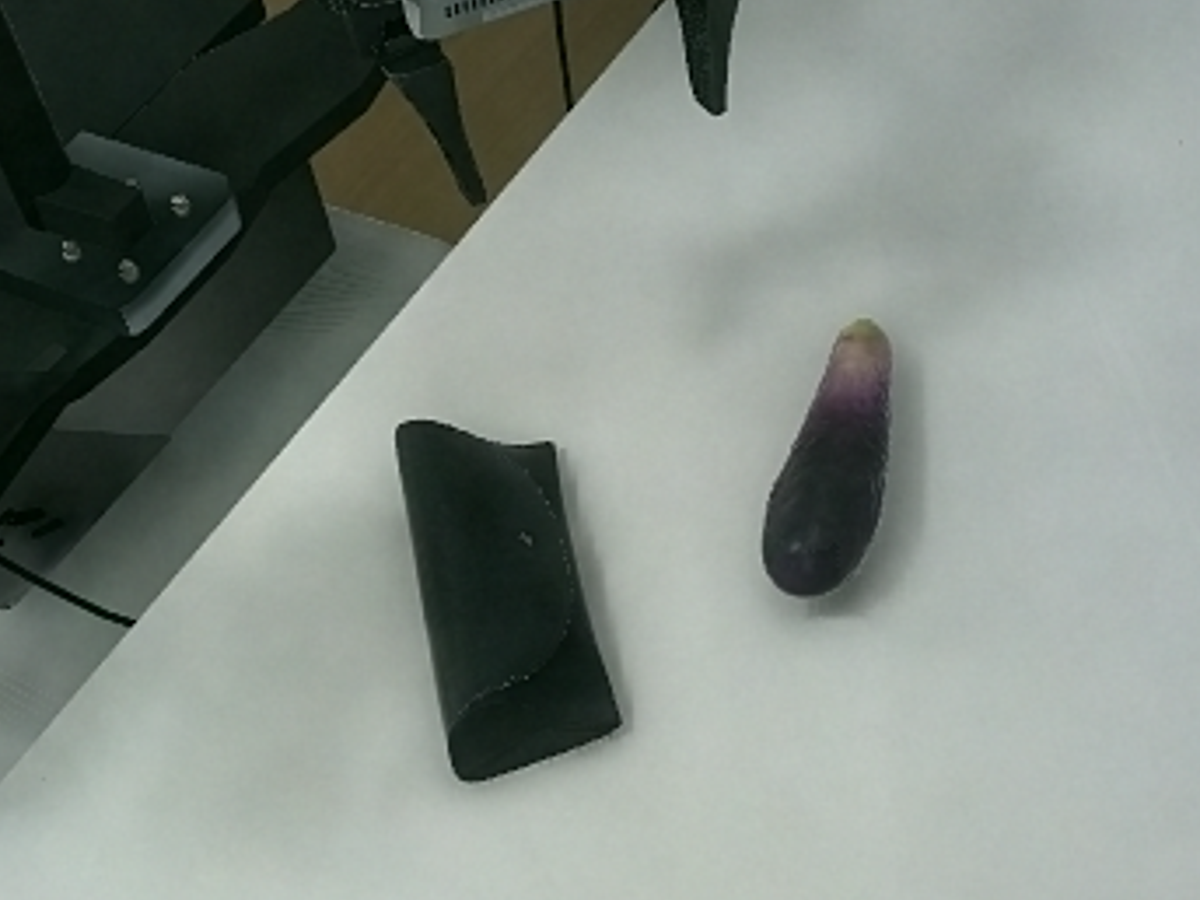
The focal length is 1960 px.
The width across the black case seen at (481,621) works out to 71 mm.
